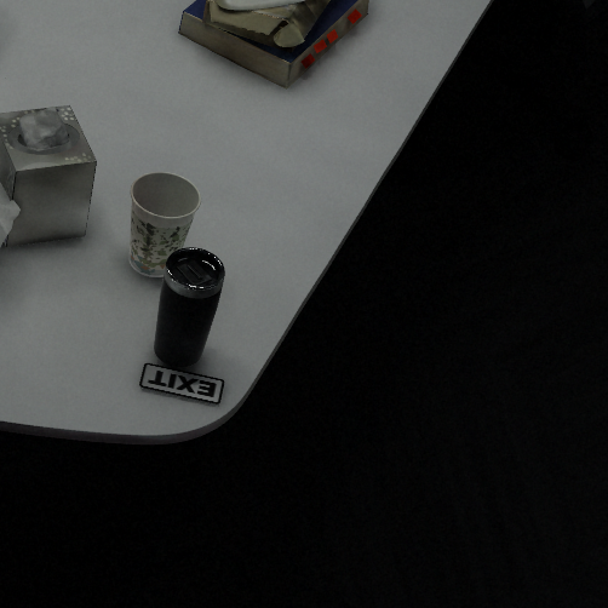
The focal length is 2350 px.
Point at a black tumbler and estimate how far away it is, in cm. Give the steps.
Position in the image: (179, 338)
Opposite edges: (157, 314), (211, 324)
Size in pixels = sqrt((211 - 157)^2 + (324 - 314)^2) = 55 px
True size ≈ 6.7 cm
Distance from the camera = focal length * true size / size in pixels = 2350 * 6.7 / 55 = 286.3 cm
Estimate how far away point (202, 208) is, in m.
3.093
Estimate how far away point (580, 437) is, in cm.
385.1
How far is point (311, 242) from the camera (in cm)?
307.1
